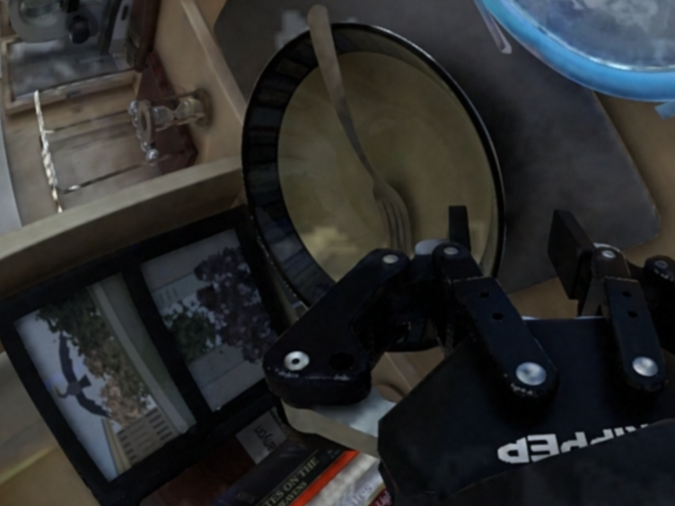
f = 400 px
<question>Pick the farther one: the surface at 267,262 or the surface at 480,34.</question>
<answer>The surface at 267,262</answer>
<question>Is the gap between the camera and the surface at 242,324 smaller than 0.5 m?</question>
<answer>Yes</answer>
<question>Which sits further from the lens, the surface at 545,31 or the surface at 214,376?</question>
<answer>The surface at 214,376</answer>
